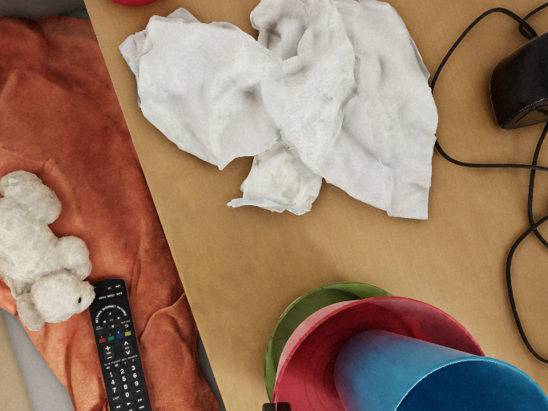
Q1. how far away is the black tv remote at pixel x=120, y=336 from the camera in this shot
A) 42.2 cm B) 67.5 cm
A1. A) 42.2 cm

Q2. I'd like to know which is nearer the camera: the white plush toy at pixel x=22, y=244 or the white crumpled sheets at pixel x=376, y=87.
A) the white crumpled sheets B) the white plush toy
A2. A) the white crumpled sheets

Q3. How far away does the surface at x=54, y=271 sit from the point where this was shot?
A) 24.0 cm B) 38.6 cm
A3. B) 38.6 cm

Q4. does the surface at x=369, y=32 sit closer to the lens than the surface at x=134, y=280 does
A) No B) Yes
A4. B) Yes

Q5. Camera-to-surface at x=467, y=396 range?
A) 16.1 cm B) 35.2 cm C) 3.4 cm D) 7.4 cm
A5. A) 16.1 cm

Q6. If I'm looking through this camera, how far away is the surface at x=22, y=348?
A) 43.8 cm B) 24.8 cm C) 14.0 cm
A6. A) 43.8 cm

Q7. Is the surface at x=502, y=353 at less than 57 cm from the camera?
A) No B) Yes
A7. B) Yes

